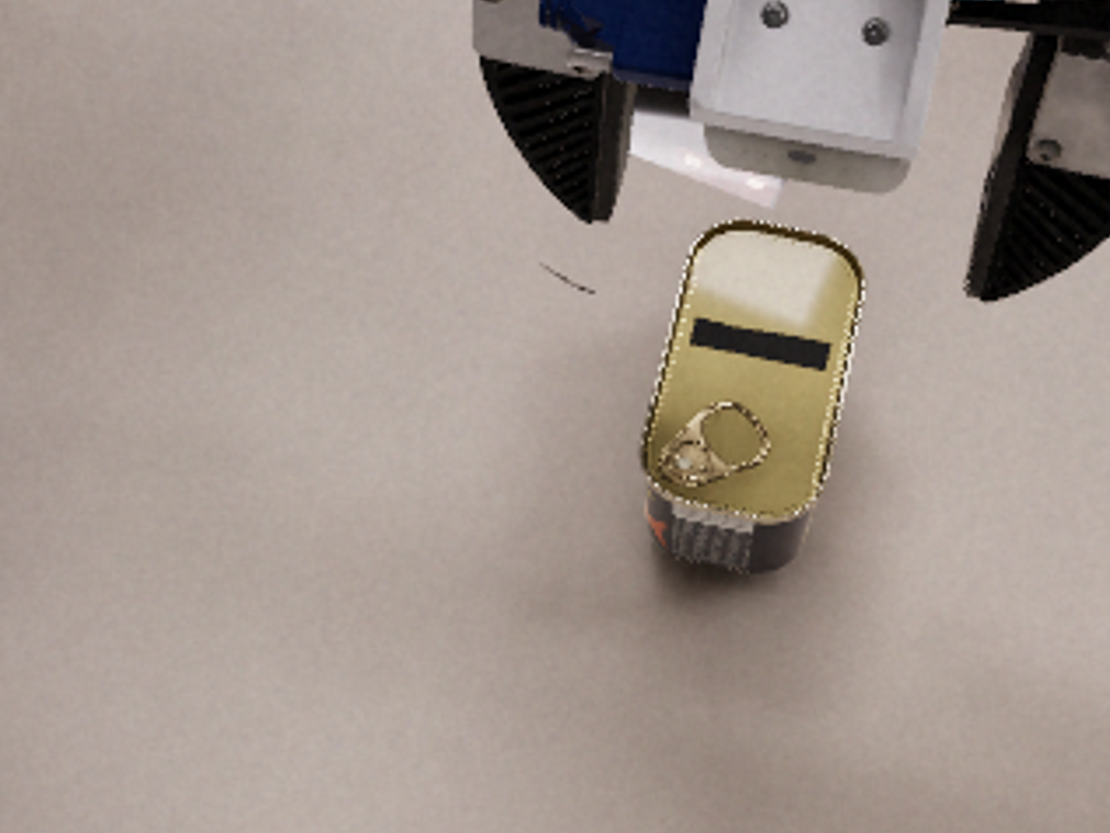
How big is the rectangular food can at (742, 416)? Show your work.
Actual span ~ 10.8 cm
Edges: (712, 563), (783, 224)
Apparent span = sqrt((783 - 712)**2 + (563 - 224)**2) = 346 px
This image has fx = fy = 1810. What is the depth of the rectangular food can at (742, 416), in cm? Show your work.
Distance = focal length * actual span / apparent span = 1810 * 10.8 / 346 = 56.5 cm
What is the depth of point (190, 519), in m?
0.569
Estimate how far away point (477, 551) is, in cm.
56.8
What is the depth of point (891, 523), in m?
0.578
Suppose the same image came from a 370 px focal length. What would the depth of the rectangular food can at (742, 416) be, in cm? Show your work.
Distance = focal length * actual span / apparent span = 370 * 10.8 / 346 = 11.5 cm
